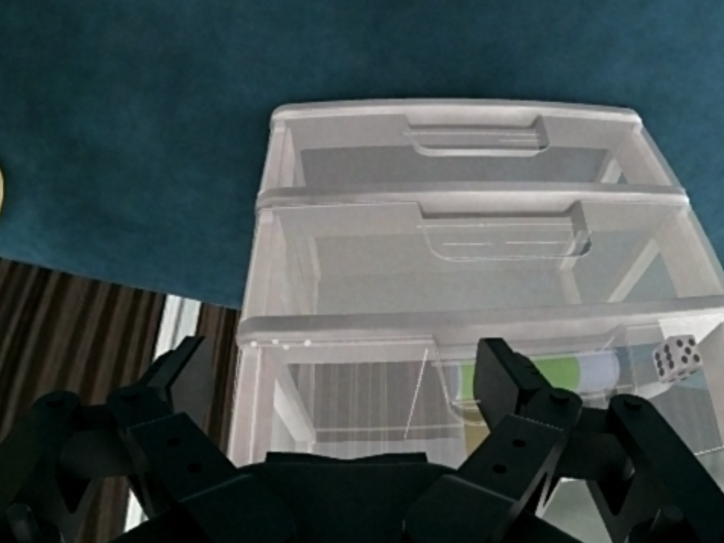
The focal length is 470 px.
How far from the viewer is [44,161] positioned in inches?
9.67

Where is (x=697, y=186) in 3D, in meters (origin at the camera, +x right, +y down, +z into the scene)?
(0.245, -0.062, 0.276)

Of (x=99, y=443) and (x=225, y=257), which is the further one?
(x=225, y=257)

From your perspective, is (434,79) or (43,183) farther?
(43,183)

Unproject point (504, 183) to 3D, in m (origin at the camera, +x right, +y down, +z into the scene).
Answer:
(0.061, -0.037, 0.191)

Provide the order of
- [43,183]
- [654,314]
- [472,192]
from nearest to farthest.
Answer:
[654,314], [472,192], [43,183]

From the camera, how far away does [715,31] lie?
0.584ft

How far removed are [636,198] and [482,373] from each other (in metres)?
0.122

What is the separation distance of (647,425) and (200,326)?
0.596 meters

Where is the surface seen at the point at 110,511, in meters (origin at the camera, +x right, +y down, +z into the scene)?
(-0.275, 0.267, 0.416)

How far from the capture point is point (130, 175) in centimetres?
26.3

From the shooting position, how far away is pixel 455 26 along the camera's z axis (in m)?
0.194

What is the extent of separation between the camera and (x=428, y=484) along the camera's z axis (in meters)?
0.075

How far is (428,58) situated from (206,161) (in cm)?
13.9

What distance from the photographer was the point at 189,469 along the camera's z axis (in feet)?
0.224

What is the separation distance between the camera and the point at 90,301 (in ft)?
1.616

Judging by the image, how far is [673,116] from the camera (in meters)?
0.229

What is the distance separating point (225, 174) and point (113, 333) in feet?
1.155

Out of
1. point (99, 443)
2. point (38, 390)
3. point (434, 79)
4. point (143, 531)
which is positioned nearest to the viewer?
point (143, 531)

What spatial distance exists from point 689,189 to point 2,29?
1.451 feet

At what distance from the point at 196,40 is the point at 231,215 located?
0.128m

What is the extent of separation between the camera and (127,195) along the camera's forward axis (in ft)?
0.910

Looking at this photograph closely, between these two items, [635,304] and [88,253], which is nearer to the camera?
[635,304]
